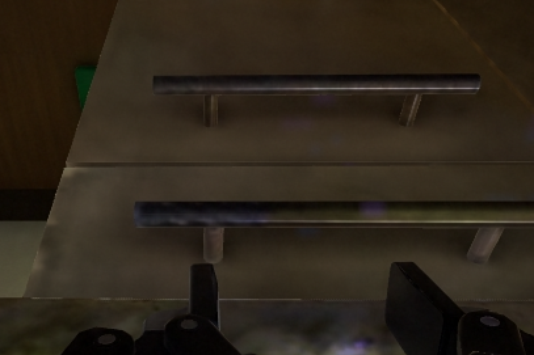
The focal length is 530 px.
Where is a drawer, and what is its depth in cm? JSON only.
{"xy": [183, 113], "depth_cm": 35.3}
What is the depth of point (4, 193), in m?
1.163
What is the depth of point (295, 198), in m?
0.286
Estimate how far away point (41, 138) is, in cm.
107.9
